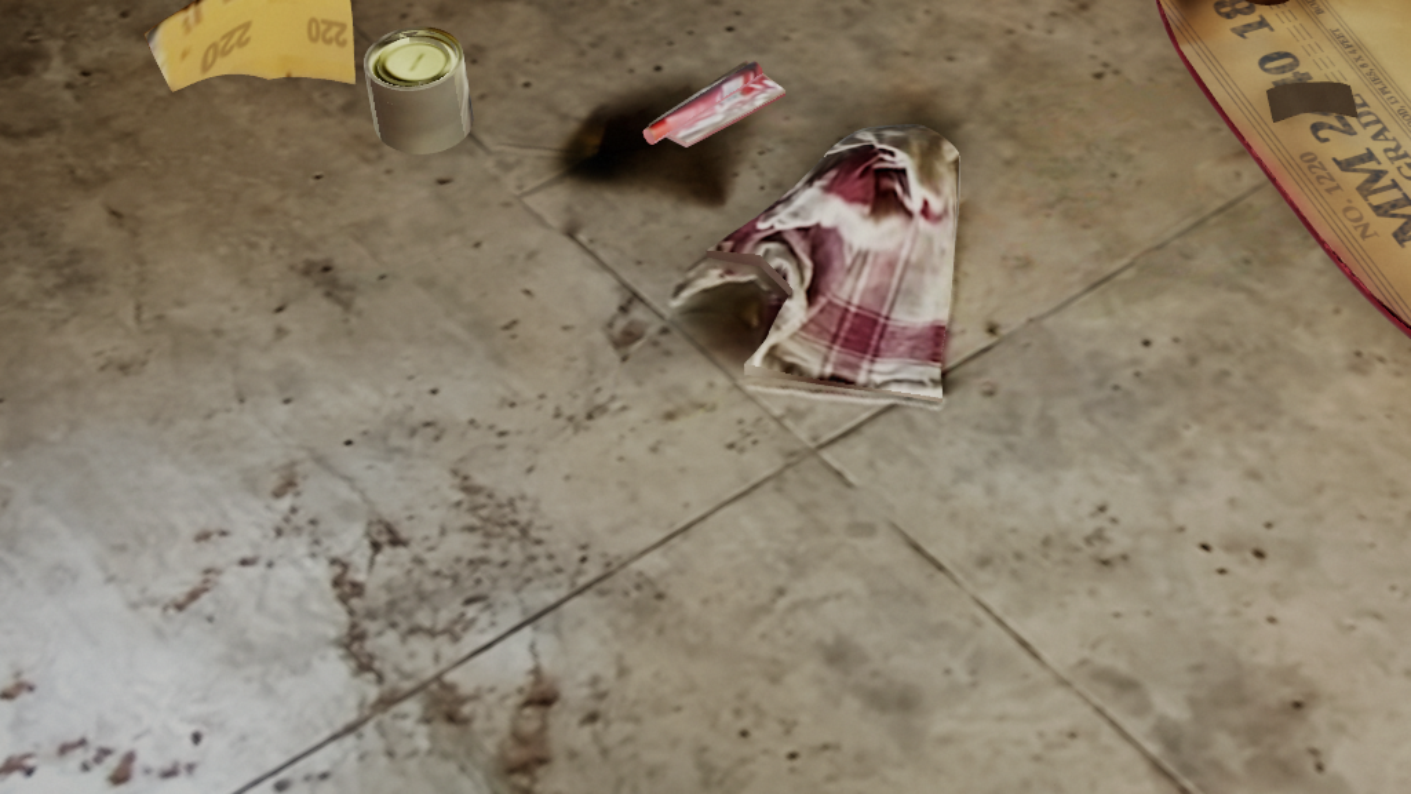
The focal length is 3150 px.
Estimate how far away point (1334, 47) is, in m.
2.58
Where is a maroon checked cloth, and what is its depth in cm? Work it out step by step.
Position in the image: (883, 232)
Edges: (715, 244), (953, 265)
Size in the image = √((953 - 715)² + (265 - 244)²) = 239 px
Actual size ≈ 18.7 cm
Depth = focal length · actual size / size in the image = 3150 · 18.7 / 239 = 246.5 cm
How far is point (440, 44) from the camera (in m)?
2.58
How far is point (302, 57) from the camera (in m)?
2.64
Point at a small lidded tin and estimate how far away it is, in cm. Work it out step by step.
Position in the image: (423, 128)
Edges: (373, 125), (472, 109)
Size in the image = √((472 - 373)² + (125 - 109)²) = 100 px
Actual size ≈ 8.2 cm
Depth = focal length · actual size / size in the image = 3150 · 8.2 / 100 = 258.3 cm
